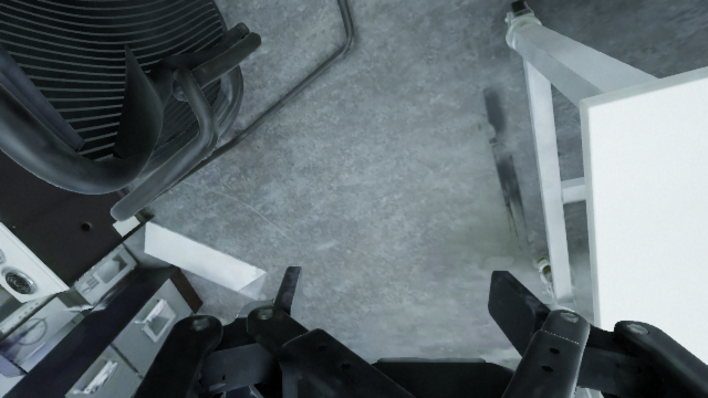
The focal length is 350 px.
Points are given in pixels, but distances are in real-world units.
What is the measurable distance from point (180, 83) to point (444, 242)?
3.568 ft

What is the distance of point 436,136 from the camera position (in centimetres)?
114.4

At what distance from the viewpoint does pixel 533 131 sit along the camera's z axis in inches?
35.35

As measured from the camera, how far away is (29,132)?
22.8 centimetres

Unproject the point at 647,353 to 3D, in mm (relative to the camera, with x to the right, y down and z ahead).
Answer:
(85, 45, 102)

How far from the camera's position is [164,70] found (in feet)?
1.70

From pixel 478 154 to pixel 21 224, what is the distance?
1499 mm

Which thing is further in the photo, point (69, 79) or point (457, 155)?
point (457, 155)

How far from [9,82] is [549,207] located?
1.07 metres

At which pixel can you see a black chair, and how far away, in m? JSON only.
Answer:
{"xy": [127, 70], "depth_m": 0.369}

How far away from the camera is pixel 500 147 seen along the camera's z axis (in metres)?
1.12

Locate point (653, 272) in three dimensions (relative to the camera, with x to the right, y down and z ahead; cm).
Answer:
(28.9, 7.1, 34.1)

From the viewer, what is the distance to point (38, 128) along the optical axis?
0.766ft

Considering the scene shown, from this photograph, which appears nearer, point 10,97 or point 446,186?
point 10,97

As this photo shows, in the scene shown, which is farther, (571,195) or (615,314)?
(571,195)

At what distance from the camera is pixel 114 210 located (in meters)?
0.63

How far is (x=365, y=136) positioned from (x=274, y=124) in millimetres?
322

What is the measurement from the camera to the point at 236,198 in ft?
4.72
